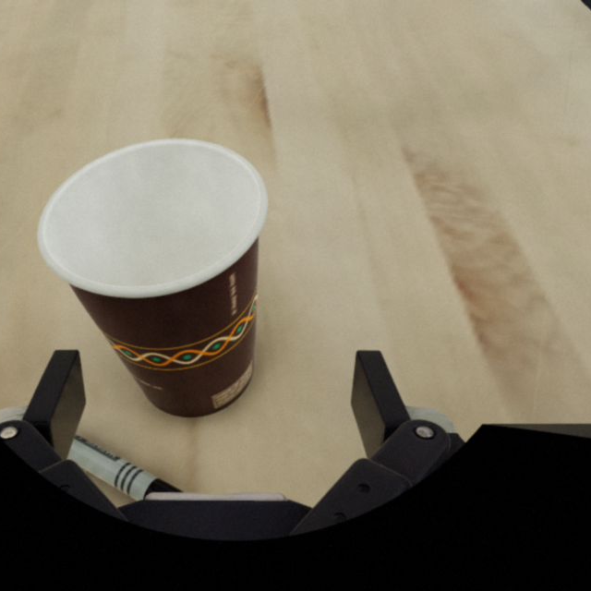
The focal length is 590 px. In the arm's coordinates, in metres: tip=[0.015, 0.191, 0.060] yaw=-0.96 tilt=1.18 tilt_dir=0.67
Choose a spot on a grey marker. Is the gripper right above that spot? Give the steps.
Grey marker: at (116, 469)
Where the gripper would land: (244, 470)
Gap right in the picture ≈ -0.056 m
Gap up in the picture ≈ -0.003 m
Picture right, in the arm's axes = (cos(yaw), sin(yaw)) = (cos(-0.96), sin(-0.96)) = (0.574, -0.819)
Picture up, in the arm's axes = (-sin(yaw), cos(yaw)) = (0.819, 0.574)
Move = gap right × picture right + gap up × picture up = -0.056 × (0.574, -0.819) + (-0.003) × (0.819, 0.574) = (-0.035, 0.044) m
Target = tip + move = (0.015, 0.191) + (-0.035, 0.044) = (-0.020, 0.235) m
Length of the move = √((-0.035)² + 0.044²) = 0.056 m
Lined up (within 0.02 m)? 0.056 ≥ 0.02, so no
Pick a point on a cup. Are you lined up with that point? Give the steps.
Cup: at (119, 237)
Where the gripper would land: (244, 470)
Gap right in the picture ≈ -0.050 m
Gap up in the picture ≈ 0.085 m
Picture right, in the arm's axes = (cos(yaw), sin(yaw)) = (cos(-0.96), sin(-0.96)) = (0.574, -0.819)
Picture up, in the arm's axes = (-sin(yaw), cos(yaw)) = (0.819, 0.574)
Move = gap right × picture right + gap up × picture up = -0.050 × (0.574, -0.819) + 0.085 × (0.819, 0.574) = (0.041, 0.090) m
Target = tip + move = (0.015, 0.191) + (0.041, 0.090) = (0.056, 0.281) m
Length of the move = √(0.041² + 0.090²) = 0.099 m
Lined up (within 0.02 m)? 0.099 ≥ 0.02, so no
